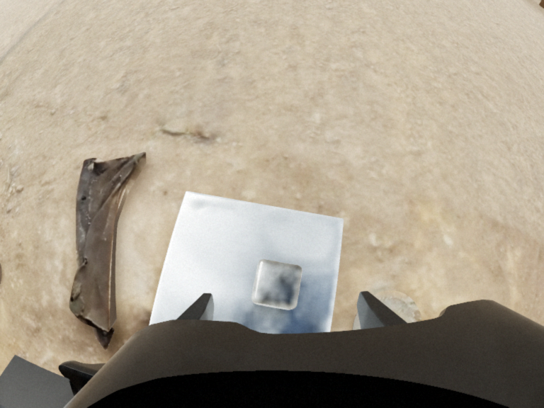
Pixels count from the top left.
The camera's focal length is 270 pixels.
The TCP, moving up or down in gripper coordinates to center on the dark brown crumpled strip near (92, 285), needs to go 6 centimeters down.
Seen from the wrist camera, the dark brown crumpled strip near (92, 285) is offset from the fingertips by 19 centimeters left.
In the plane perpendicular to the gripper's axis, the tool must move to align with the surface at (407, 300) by 13 centimeters right and 9 centimeters down.
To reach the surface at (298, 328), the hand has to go right.
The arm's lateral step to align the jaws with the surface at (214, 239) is 5 centimeters left.
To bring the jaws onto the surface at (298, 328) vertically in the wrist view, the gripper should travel 6 centimeters down.
